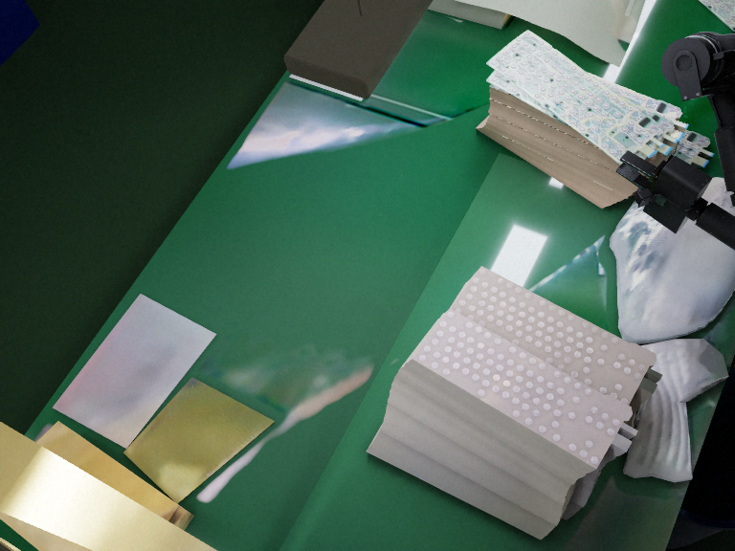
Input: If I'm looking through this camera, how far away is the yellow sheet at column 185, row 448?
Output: 1.57 m
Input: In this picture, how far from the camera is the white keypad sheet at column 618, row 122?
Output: 1.52 m
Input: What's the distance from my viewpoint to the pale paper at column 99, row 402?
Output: 1.64 m
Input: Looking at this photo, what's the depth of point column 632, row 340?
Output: 1.54 m
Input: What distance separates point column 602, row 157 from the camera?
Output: 1.60 m
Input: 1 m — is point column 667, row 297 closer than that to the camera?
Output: no
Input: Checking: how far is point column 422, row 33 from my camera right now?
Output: 2.01 m
